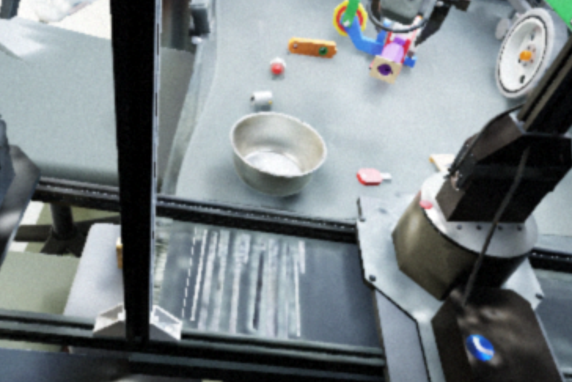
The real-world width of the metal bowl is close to 4.4 inches.
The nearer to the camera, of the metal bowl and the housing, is the metal bowl.
